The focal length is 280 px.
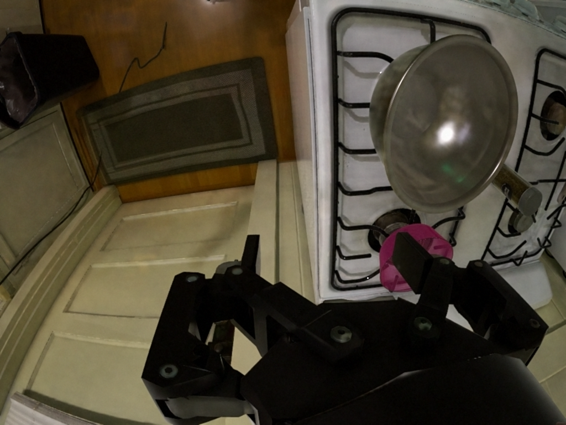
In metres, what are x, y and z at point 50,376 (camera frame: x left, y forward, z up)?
(0.754, 0.552, -0.529)

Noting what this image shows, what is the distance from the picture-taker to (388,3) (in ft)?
0.77

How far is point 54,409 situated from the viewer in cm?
43.1

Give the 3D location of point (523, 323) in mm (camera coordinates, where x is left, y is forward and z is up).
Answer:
(-88, 68, -41)

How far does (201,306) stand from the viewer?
0.10 metres

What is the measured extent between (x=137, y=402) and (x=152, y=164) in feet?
3.68

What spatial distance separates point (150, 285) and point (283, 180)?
68.0 centimetres

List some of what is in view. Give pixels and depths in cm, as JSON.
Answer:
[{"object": "spice container", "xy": [508, 184], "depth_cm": 31.9}, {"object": "metal container", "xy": [465, 97], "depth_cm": 25.6}, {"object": "waste bin", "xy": [62, 58], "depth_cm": 76.1}, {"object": "door mat", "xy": [170, 108], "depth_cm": 115.8}, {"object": "stove grate", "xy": [426, 19], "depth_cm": 23.2}]

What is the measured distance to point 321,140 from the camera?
0.34 m

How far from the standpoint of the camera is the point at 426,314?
0.08 meters

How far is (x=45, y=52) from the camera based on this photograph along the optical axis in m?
0.66

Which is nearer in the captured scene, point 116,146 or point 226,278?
point 226,278

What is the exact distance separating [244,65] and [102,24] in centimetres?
75.5

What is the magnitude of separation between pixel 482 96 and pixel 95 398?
1.03 m

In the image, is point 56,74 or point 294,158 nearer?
point 56,74

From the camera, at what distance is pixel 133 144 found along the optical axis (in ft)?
4.09

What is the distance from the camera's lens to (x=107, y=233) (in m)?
1.19

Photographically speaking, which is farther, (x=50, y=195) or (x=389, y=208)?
(x=50, y=195)
